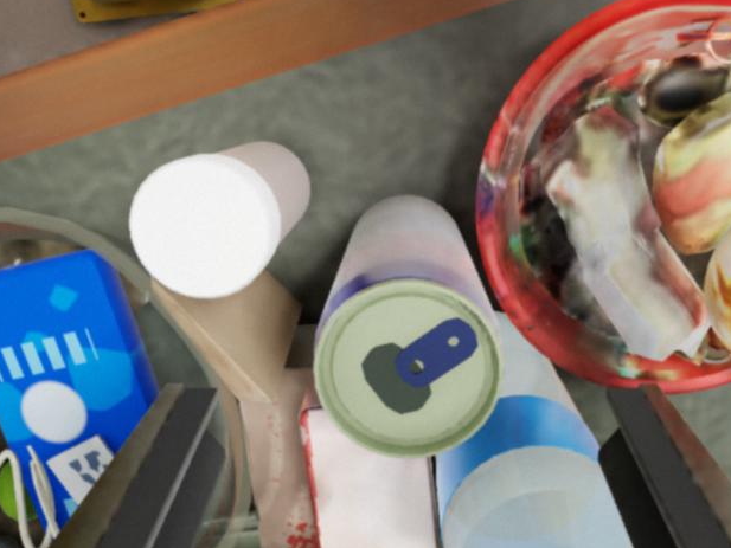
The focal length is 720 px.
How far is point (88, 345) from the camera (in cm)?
31.1
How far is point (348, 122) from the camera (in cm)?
35.6
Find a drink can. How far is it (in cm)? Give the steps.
Location: (408, 340)
Edge pixels: (312, 368), (486, 295)
Size in pixels = √((486 − 312)² + (368 − 295)²) = 189 px
Physical size ≈ 5.5 cm
Distance from the camera = focal length × physical size ÷ size in pixels = 720 × 5.5 ÷ 189 = 21.0 cm
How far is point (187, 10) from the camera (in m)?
0.801
